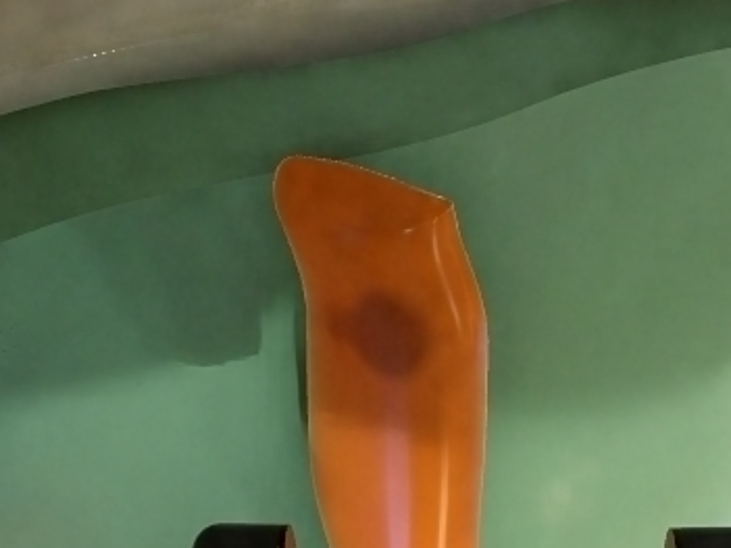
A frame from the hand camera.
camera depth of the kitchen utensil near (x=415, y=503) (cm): 11.9
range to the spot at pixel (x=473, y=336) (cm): 10.3
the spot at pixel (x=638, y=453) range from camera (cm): 17.4
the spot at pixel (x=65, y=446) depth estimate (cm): 12.9
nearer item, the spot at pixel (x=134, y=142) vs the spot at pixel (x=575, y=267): spot at pixel (x=134, y=142)
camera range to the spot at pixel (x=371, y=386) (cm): 10.7
